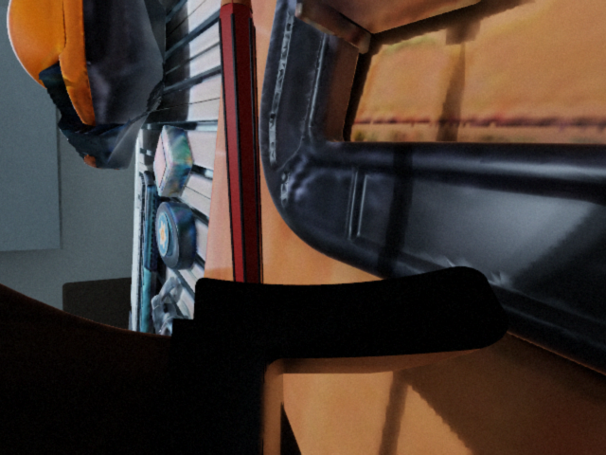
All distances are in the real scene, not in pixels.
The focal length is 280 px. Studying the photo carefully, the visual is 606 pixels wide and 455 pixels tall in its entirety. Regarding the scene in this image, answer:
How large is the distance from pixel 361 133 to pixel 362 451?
0.137 m

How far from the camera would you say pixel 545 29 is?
74 mm

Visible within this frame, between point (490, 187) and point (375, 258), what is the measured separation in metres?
0.039

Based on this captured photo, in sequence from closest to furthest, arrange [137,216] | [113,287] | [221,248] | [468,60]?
[468,60] → [221,248] → [137,216] → [113,287]

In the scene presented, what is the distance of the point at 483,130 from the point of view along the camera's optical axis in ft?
0.280

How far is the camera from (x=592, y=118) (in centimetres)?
6.8

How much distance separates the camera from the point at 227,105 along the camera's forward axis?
58 millimetres

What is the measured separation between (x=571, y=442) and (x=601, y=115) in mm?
80

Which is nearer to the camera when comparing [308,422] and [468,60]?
[468,60]

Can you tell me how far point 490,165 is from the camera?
68 mm

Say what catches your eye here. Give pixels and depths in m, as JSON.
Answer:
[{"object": "small box", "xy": [174, 156], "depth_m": 0.289}, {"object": "round black disc", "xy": [169, 222], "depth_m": 0.300}, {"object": "red pencil", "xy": [237, 52], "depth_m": 0.054}]

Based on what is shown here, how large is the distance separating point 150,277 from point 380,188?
390 millimetres

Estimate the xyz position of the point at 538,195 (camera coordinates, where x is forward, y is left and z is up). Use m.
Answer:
(0.063, -0.052, 0.007)

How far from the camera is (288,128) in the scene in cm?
13.2

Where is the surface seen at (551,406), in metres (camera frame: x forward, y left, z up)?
(0.074, -0.064, -0.046)

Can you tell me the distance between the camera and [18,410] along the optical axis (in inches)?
0.68

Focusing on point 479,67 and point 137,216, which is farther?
point 137,216

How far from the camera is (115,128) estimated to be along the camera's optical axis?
0.317m
